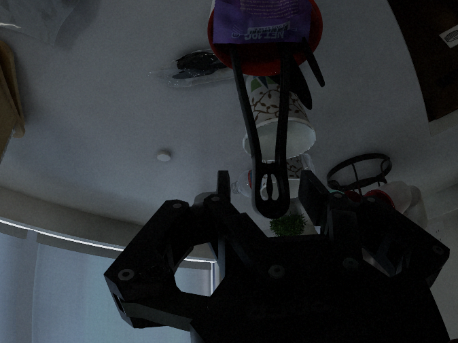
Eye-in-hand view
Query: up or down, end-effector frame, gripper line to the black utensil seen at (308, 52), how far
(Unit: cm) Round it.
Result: up by 9 centimeters
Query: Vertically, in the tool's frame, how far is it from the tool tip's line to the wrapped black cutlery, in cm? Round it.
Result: up by 7 centimeters
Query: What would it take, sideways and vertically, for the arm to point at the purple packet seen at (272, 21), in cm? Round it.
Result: right by 1 centimeter, up by 11 centimeters
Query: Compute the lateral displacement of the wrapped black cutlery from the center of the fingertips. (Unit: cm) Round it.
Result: left by 8 centimeters
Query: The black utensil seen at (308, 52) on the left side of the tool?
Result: nope
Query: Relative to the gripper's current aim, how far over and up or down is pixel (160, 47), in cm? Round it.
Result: left by 10 centimeters, up by 11 centimeters
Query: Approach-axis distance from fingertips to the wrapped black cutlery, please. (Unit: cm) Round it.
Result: 18 centimeters
